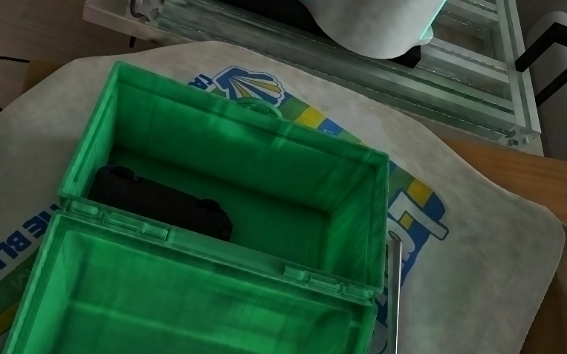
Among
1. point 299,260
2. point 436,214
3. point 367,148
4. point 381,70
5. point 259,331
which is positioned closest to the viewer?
point 259,331

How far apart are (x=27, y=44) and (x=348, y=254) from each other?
4.716 feet

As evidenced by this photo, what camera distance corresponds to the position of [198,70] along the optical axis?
1.188ft

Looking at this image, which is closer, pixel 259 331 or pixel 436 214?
pixel 259 331

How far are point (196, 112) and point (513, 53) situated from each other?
2.224 ft

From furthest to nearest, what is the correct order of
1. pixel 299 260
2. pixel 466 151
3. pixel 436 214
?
pixel 466 151 → pixel 436 214 → pixel 299 260

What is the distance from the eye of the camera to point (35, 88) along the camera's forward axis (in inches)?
11.96

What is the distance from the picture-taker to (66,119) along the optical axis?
30.5 cm

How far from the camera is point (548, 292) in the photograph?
14.59 inches

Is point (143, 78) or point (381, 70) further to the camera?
point (381, 70)

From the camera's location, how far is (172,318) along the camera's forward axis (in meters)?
0.259

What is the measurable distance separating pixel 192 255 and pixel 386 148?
178 mm

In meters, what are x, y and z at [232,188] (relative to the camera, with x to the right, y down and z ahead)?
(-0.028, 0.007, 0.318)

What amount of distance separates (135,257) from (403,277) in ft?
0.517

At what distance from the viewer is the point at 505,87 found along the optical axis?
78.1 centimetres

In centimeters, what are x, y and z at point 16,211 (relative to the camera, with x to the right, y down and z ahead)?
(-12.7, 1.6, 27.3)

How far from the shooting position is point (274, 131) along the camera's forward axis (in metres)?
0.286

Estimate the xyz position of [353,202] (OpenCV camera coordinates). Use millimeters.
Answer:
(36, 13, 304)

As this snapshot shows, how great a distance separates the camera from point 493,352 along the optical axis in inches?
12.52

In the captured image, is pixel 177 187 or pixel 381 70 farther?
pixel 381 70

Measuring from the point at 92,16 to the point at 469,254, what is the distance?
50.2cm

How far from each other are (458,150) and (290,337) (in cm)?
20.4

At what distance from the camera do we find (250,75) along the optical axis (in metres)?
0.377
